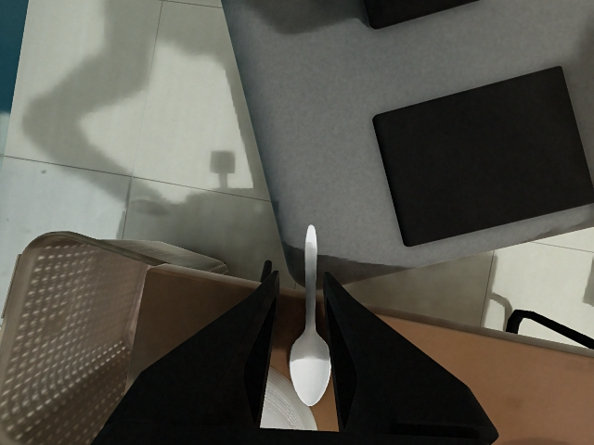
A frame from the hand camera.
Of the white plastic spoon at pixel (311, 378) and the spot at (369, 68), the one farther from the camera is the spot at (369, 68).
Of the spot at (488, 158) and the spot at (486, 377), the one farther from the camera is the spot at (488, 158).
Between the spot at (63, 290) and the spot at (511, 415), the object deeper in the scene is the spot at (63, 290).
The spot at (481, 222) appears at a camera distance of 18.9 centimetres.
